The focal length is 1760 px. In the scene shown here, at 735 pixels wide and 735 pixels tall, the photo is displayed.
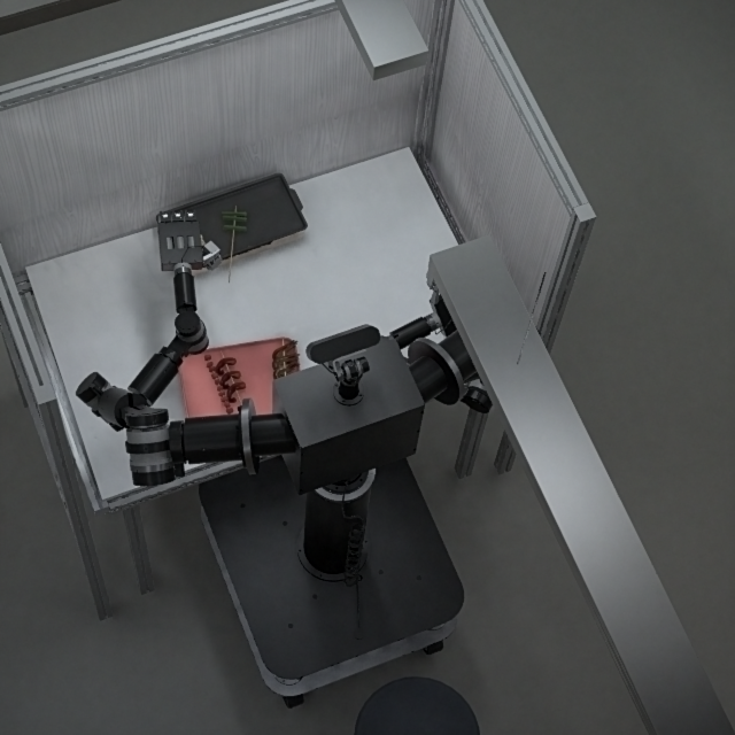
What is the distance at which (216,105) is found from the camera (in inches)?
170.44

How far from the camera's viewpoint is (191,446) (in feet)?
12.43

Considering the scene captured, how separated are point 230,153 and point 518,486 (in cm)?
138.5

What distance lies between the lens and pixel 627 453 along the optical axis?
5287mm

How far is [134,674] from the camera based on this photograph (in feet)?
16.14

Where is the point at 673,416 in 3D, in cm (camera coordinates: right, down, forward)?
(92.9, 14.8, 534.7)

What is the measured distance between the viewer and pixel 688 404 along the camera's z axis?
536.6cm

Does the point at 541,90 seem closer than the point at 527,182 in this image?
No

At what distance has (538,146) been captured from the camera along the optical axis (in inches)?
156.98

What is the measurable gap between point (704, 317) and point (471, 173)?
1267mm

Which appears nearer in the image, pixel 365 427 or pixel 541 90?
pixel 365 427

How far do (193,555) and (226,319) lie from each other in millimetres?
842

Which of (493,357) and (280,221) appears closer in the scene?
(493,357)

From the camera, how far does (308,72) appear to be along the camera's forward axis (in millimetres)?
4355

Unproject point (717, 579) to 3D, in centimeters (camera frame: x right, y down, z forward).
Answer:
(101.9, 61.7, 513.1)

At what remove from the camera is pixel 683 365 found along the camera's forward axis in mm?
5422

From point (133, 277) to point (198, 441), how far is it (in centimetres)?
95.4
